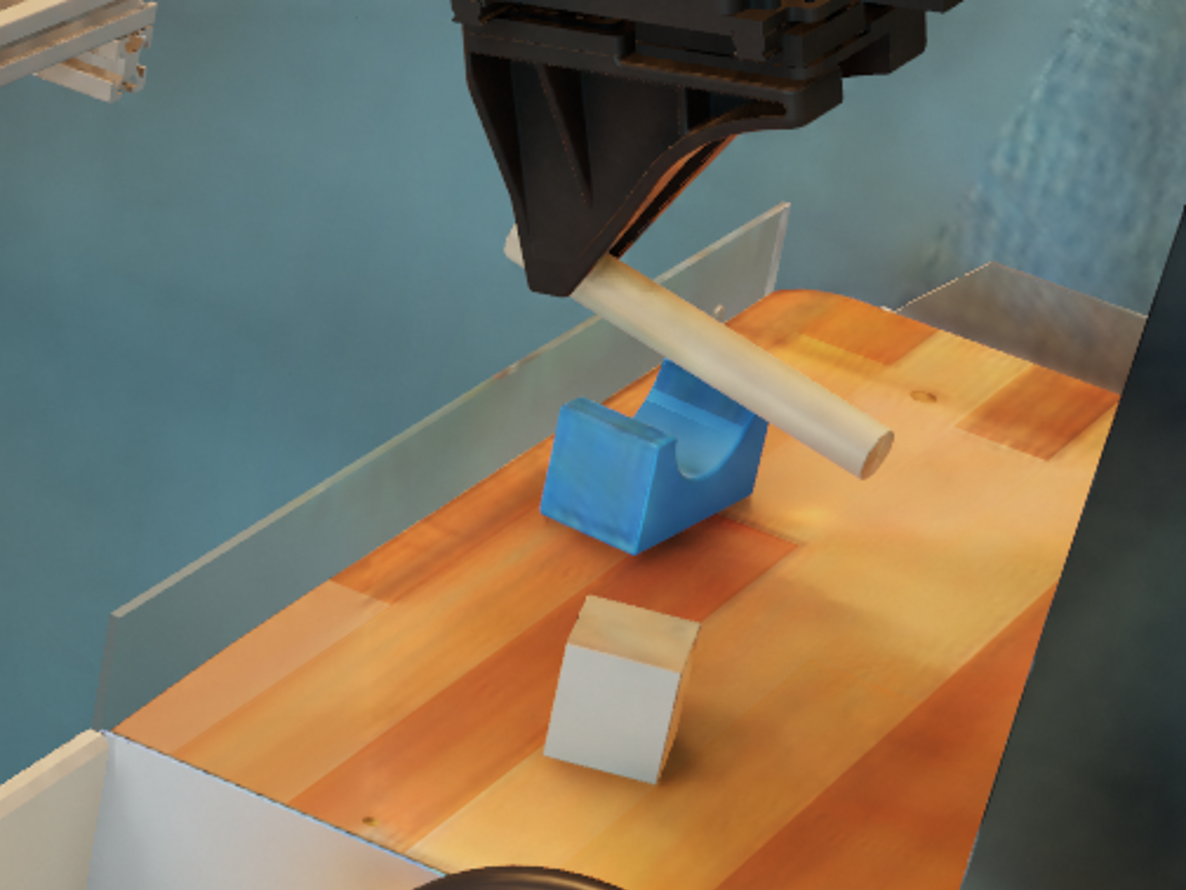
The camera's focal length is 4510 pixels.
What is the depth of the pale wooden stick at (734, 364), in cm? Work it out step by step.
True size: about 1.5 cm
Edges: (719, 390), (749, 341)
Apparent size = sqrt((749 - 719)^2 + (390 - 341)^2) = 57 px
Distance = focal length * true size / apparent size = 4510 * 1.5 / 57 = 118.7 cm
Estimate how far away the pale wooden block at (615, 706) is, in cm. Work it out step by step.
True size: about 4.0 cm
Edges: (600, 769), (641, 607)
Apparent size = sqrt((641 - 600)^2 + (769 - 607)^2) = 167 px
Distance = focal length * true size / apparent size = 4510 * 4.0 / 167 = 108.0 cm
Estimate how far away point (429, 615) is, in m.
1.11
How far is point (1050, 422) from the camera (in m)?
1.29
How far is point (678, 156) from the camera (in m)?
1.11
